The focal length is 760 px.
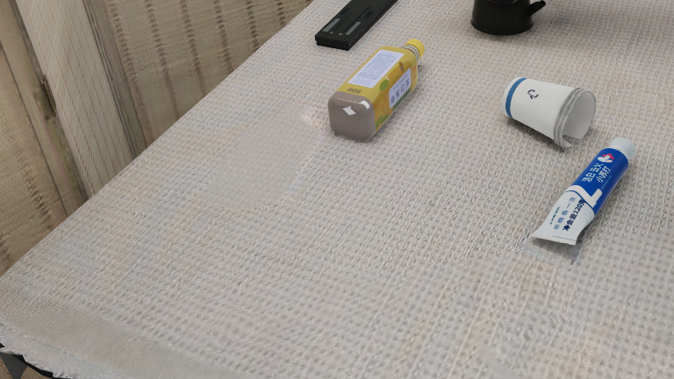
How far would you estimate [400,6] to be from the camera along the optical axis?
1.29 metres

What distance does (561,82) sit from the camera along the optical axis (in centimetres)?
106.6

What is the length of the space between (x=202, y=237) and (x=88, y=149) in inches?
13.29

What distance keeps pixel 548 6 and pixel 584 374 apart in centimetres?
74.7

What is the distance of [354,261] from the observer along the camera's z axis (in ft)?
2.69

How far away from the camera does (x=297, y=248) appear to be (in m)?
0.84

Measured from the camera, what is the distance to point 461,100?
3.442ft

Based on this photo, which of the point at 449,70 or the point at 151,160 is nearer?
the point at 151,160

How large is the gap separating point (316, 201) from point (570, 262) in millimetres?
297

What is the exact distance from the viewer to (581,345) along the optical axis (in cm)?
70.8

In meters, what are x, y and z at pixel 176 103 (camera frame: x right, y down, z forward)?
(-0.329, -0.176, 1.559)

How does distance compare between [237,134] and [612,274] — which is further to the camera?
[237,134]

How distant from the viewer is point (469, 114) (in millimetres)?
1019

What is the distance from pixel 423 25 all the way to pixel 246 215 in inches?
20.10

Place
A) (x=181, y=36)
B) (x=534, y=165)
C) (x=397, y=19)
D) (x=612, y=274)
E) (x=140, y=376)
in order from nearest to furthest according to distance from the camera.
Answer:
(x=140, y=376) < (x=612, y=274) < (x=534, y=165) < (x=397, y=19) < (x=181, y=36)

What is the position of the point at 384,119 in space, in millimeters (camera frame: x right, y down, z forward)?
(64, -93, 1009)

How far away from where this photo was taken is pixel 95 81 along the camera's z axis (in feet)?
4.23

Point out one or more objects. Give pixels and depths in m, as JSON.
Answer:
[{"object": "white paper cup", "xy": [526, 103], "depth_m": 0.952}, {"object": "long black slab", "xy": [344, 36], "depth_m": 1.184}, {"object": "yellow drink bottle", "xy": [396, 71], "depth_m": 1.016}]
